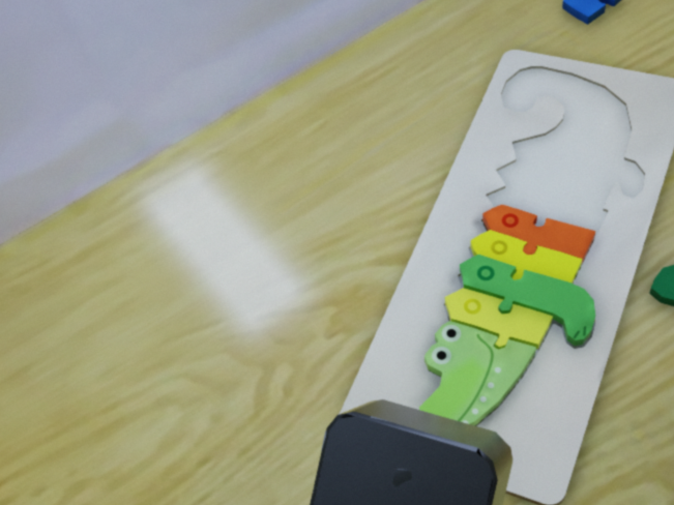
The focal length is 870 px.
In the comparison between pixel x=412, y=10 and pixel x=441, y=497, the closer to the camera is pixel x=441, y=497.
Going straight from pixel x=275, y=487 to pixel x=412, y=10 covers 36.7 cm.
From the camera's viewpoint, the farther of pixel x=303, y=437 and pixel x=486, y=123 is pixel x=486, y=123.
From the viewpoint of this photo, pixel x=157, y=199 is 59.7 cm away.
Pixel x=86, y=346 has a depth from the camera of 54.4 cm.
As far as I can tell, pixel x=275, y=487 is 47.6 cm from the camera.
